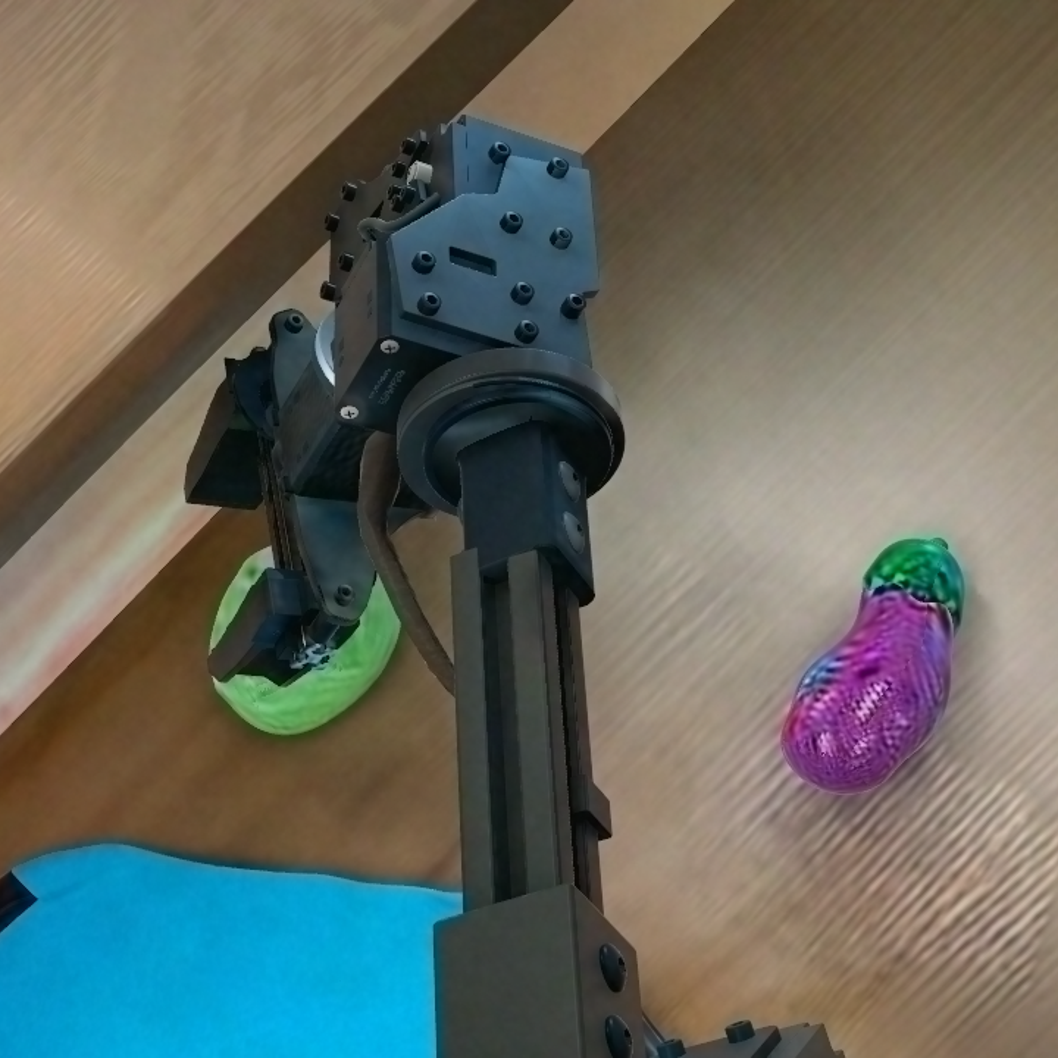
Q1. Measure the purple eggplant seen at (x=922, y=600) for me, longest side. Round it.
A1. 3 in

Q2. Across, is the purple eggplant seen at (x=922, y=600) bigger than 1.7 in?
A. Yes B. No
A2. B. No

